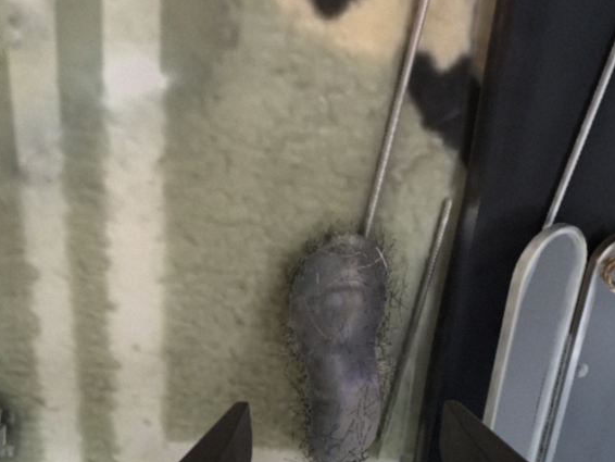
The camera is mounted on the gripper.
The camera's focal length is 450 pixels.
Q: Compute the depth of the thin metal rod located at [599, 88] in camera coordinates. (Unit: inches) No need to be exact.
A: ~4 in.
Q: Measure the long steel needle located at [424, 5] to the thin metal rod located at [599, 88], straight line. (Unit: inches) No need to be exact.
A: ~2 in.
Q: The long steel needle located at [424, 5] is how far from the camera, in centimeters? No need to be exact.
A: ~12 cm.
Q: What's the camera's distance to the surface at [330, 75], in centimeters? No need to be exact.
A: ~12 cm.
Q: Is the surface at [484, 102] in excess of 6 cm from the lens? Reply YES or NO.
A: YES.
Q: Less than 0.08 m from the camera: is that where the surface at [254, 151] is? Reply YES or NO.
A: NO.
